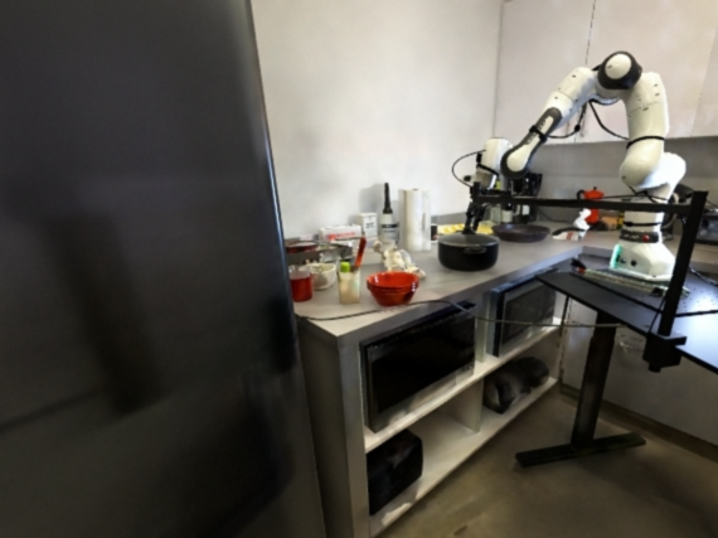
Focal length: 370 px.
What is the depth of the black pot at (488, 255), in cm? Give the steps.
Real size ≈ 23.2 cm
Opposite edges: (437, 256), (497, 258)
Apparent size = √((497 − 437)² + (258 − 256)²) = 60 px
Depth = focal length × real size / apparent size = 370 × 23.2 / 60 = 143.1 cm
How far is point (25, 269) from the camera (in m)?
0.537
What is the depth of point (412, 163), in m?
1.994
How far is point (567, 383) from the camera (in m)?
2.135
